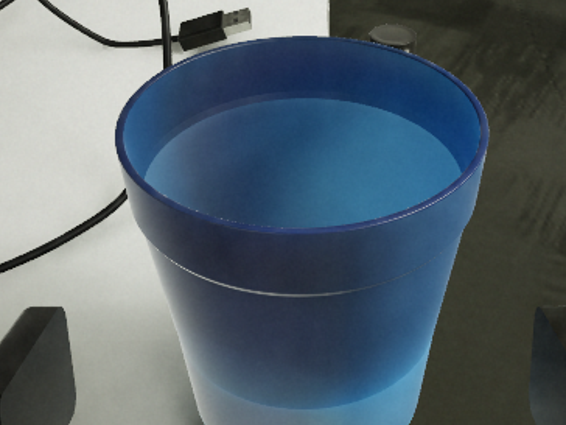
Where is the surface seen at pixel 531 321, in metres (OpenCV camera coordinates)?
(0.319, 0.140, 1.085)

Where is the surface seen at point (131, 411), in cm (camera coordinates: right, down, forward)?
(-3.9, 5.1, 22.2)

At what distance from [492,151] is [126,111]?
4.186 feet

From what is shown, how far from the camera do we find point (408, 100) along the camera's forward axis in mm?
200

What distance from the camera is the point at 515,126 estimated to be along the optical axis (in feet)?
4.76

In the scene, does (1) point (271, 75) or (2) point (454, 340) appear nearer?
(1) point (271, 75)

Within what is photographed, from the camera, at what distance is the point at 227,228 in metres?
0.15

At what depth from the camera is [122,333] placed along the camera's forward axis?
24.4cm

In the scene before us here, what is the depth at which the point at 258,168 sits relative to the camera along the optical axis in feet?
0.72

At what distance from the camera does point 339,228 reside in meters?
0.14

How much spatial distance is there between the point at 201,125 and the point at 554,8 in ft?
5.83

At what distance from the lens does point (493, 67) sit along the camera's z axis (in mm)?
1619

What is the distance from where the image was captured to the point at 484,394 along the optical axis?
994 mm

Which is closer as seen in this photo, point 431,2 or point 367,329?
point 367,329

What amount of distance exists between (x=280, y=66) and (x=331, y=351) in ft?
0.24

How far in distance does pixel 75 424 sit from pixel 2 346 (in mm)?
85

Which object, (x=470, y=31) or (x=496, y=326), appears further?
(x=470, y=31)
